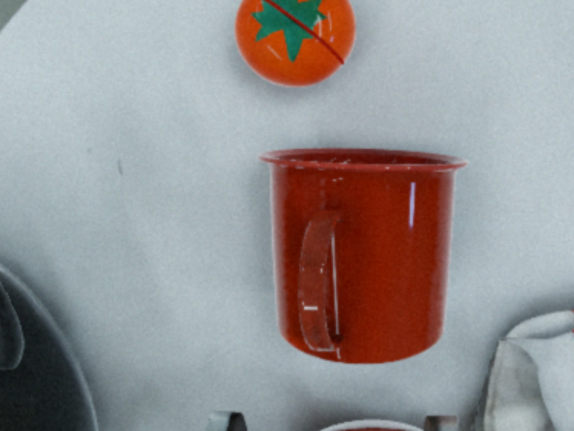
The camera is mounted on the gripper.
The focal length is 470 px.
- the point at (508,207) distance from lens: 23.4 centimetres.
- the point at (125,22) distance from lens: 25.6 centimetres.
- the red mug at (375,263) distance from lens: 16.9 centimetres.
